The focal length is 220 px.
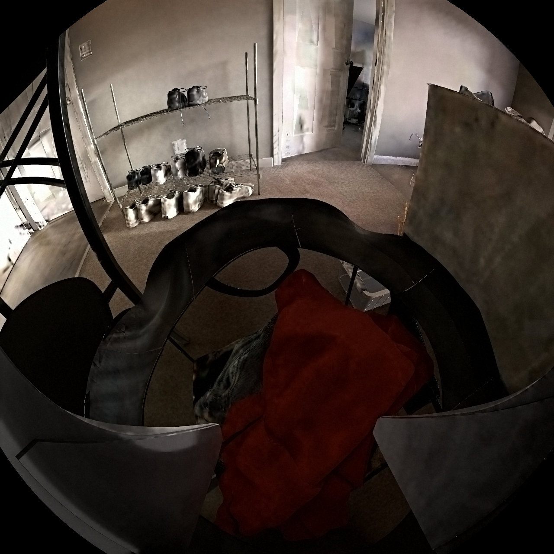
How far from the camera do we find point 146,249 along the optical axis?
3.391 feet

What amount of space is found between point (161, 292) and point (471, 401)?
31.1 centimetres

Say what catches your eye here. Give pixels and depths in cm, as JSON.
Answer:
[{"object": "shoe rack", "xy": [256, 107], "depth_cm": 90.1}, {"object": "white trainer", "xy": [162, 174], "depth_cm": 119.1}, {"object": "tennis shoe", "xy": [169, 205], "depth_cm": 114.4}, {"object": "black chair", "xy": [62, 311], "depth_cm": 24.6}, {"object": "running shoe", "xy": [236, 193], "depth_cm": 124.1}]

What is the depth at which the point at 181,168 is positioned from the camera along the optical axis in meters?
1.216

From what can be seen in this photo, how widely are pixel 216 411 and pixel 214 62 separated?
1.752 meters

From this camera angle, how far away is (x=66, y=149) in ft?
0.607

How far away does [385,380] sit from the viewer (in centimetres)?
15.2

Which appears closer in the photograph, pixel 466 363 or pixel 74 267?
pixel 466 363

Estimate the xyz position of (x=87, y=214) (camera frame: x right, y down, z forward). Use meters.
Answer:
(-0.308, -0.102, 0.262)

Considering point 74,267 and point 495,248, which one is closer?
point 495,248

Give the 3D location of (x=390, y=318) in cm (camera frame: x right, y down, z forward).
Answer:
(11.8, 4.4, 21.0)

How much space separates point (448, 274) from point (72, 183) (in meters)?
0.491

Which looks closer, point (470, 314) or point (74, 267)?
point (470, 314)

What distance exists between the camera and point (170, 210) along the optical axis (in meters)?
1.169

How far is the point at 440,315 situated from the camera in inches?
6.03

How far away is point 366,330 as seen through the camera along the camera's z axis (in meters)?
0.179

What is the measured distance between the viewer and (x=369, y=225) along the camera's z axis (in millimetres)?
1141

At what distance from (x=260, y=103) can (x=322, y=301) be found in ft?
5.305
